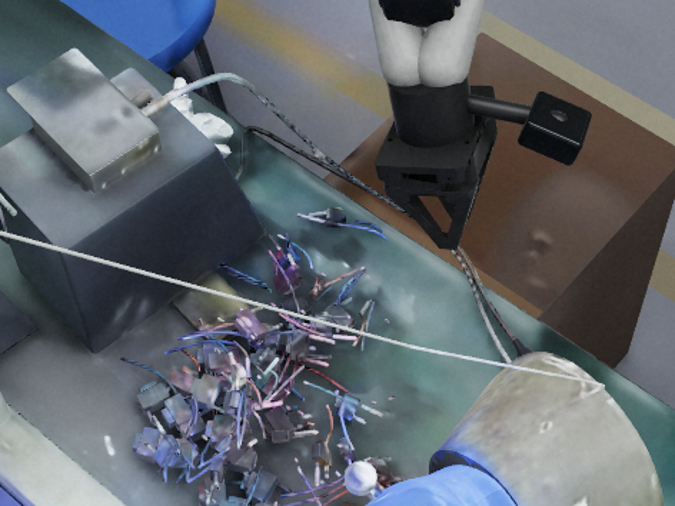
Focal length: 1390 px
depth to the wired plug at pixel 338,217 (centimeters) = 118.3
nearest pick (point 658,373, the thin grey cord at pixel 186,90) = thin grey cord at pixel 186,90
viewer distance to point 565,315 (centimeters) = 155.7
